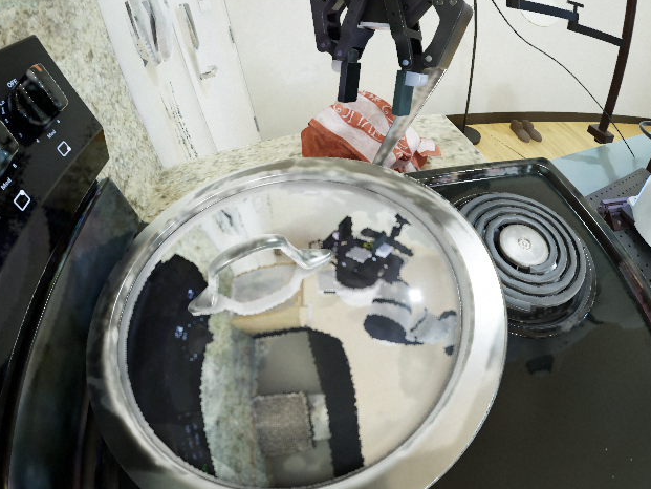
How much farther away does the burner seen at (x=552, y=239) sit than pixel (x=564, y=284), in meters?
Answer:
0.034
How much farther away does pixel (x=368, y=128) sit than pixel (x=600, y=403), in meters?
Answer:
0.229
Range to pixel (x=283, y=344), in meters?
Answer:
0.172
